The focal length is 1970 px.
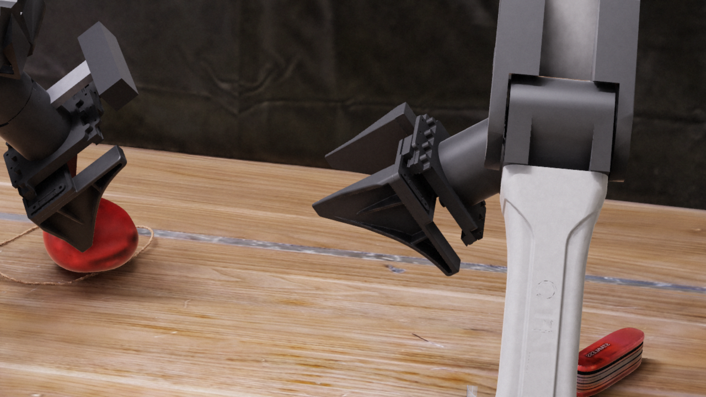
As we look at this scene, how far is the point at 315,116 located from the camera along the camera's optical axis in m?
2.19

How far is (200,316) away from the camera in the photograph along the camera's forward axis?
1775 millimetres

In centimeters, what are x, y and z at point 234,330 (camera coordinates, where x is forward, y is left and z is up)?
(175.0, 10.6, -11.7)

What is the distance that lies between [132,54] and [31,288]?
1.499 feet

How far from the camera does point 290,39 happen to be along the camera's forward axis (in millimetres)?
2156

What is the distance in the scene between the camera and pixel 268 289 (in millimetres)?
1849

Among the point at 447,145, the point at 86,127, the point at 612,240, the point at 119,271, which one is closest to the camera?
the point at 447,145

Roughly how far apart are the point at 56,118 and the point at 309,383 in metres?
0.33

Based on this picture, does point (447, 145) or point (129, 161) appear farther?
point (129, 161)

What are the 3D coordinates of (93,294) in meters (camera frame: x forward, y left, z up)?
(1.805, 0.238, -0.088)

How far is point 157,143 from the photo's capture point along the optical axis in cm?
223.0

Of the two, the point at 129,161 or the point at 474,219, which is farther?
the point at 129,161

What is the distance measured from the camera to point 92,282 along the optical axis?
1835 millimetres

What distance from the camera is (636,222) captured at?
211.1cm

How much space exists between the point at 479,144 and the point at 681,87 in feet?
2.25

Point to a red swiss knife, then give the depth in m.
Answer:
[605,360], 1.671 m

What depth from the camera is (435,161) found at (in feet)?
5.06

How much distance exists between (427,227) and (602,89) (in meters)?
0.32
